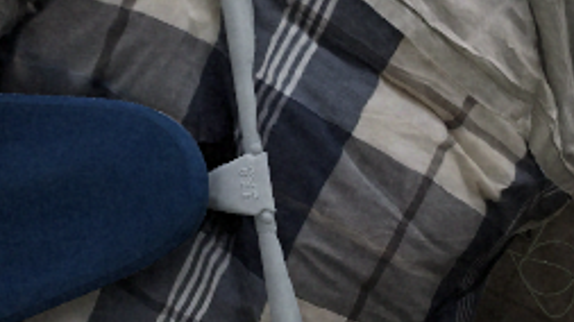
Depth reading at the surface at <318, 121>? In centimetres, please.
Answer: around 34.7 cm
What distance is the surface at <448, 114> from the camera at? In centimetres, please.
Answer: around 34.0 cm
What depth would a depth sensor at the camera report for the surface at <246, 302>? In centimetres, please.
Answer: around 37.7 cm
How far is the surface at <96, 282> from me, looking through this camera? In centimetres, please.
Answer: around 35.5 cm
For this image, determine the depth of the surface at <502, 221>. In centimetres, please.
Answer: around 36.8 cm
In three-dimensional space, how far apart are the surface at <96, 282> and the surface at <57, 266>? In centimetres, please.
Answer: around 3.3 cm
